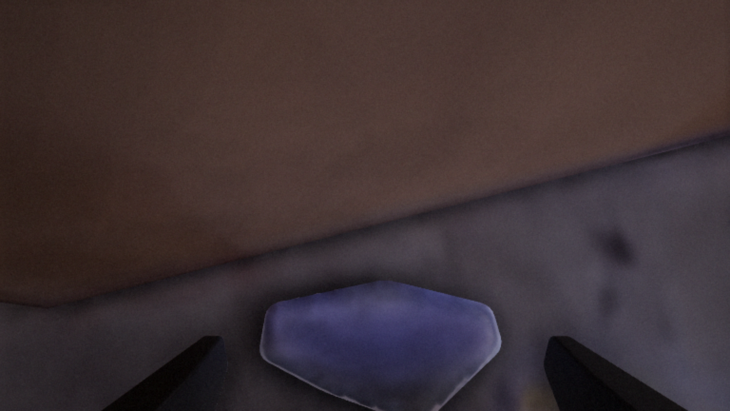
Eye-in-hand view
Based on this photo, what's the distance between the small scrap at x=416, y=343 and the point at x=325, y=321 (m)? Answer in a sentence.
Measured point to point, the small scrap at x=416, y=343 and the point at x=325, y=321 are 0.026m apart.
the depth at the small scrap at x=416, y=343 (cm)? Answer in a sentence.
Along the camera's viewing axis, the small scrap at x=416, y=343 is 9.7cm out.
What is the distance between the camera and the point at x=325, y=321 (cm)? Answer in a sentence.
The point at x=325, y=321 sits 9.8cm from the camera.
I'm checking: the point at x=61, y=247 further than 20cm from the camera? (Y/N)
N
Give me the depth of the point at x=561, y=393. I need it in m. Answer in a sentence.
The point at x=561, y=393 lies at roughly 0.080m from the camera.
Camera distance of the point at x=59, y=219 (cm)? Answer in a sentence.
From the lens, the point at x=59, y=219 is about 6.6cm away.
